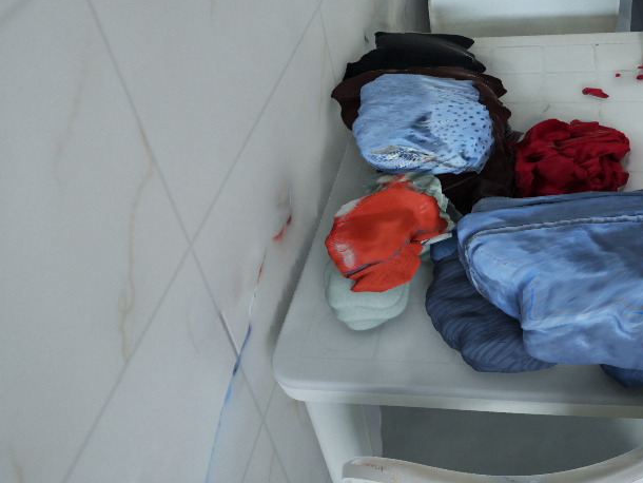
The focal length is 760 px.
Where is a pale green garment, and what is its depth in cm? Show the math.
Pixel: (369, 309)
Opposite edges: (324, 289), (402, 312)
Size in pixels = √((402 - 324)² + (312 - 289)²) = 81 px
Actual size ≈ 10.1 cm
Distance = focal length · actual size / size in pixels = 760 · 10.1 / 81 = 94.8 cm
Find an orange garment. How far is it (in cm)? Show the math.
Pixel: (394, 232)
Opposite edges: (333, 260), (440, 216)
Size in pixels = √((440 - 333)² + (260 - 216)²) = 116 px
Actual size ≈ 14.7 cm
Distance = focal length · actual size / size in pixels = 760 · 14.7 / 116 = 96.3 cm
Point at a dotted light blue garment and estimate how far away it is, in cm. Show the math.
Pixel: (452, 133)
Opposite edges: (353, 122), (494, 126)
Size in pixels = √((494 - 353)² + (126 - 122)²) = 141 px
Actual size ≈ 20.1 cm
Distance = focal length · actual size / size in pixels = 760 · 20.1 / 141 = 108.3 cm
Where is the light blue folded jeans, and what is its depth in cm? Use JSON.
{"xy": [635, 246], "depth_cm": 81.8}
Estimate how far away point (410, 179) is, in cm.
100.7
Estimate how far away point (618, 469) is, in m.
0.691
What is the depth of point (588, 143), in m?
1.149
